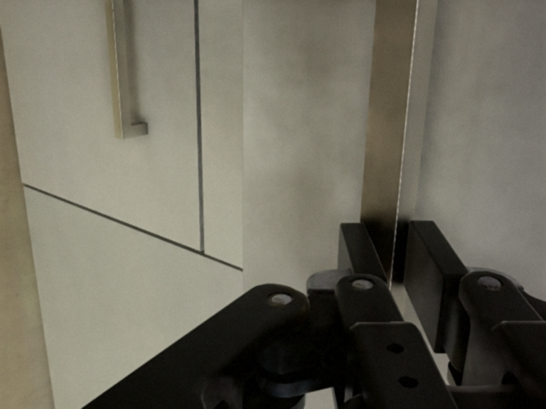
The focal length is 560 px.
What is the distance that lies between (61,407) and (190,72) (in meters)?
0.622

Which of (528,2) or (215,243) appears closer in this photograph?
(528,2)

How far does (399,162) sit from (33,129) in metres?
0.655

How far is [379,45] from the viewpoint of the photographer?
0.484 ft

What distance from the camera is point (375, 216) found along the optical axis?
0.531 ft

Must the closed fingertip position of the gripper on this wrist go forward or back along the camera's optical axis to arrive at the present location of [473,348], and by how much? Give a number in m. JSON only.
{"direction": "back", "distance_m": 0.054}

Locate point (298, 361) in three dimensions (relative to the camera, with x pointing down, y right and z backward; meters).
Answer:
(0.033, 0.005, -0.117)

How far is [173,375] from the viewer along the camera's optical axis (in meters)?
0.092

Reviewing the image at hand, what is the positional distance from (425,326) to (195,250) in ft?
1.463

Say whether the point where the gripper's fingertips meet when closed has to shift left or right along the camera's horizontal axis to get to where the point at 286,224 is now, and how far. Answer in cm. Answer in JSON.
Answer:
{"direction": "left", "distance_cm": 2.8}

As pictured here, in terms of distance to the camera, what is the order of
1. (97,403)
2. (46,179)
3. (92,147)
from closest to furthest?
1. (97,403)
2. (92,147)
3. (46,179)

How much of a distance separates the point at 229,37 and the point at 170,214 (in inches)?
7.75

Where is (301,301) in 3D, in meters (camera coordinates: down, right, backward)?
(0.020, 0.006, -0.116)

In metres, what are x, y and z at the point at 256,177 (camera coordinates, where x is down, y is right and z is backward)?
(-0.011, -0.007, -0.231)

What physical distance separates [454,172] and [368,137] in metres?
0.038

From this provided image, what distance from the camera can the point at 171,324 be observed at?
2.060ft

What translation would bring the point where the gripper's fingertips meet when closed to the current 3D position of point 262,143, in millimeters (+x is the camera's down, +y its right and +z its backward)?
(-39, -37, -56)

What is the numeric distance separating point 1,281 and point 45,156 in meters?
0.279

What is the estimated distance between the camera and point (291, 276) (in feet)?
0.763

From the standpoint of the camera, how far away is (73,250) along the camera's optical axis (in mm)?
722

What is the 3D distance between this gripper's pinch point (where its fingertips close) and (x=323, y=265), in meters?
0.054

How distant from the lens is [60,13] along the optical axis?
0.610 meters

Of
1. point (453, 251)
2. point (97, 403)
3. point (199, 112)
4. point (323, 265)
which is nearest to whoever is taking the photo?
point (97, 403)

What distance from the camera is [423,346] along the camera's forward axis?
9.3 cm

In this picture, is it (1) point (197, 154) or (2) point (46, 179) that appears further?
(2) point (46, 179)

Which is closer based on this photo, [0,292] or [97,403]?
[97,403]

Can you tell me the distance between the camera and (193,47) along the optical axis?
499mm
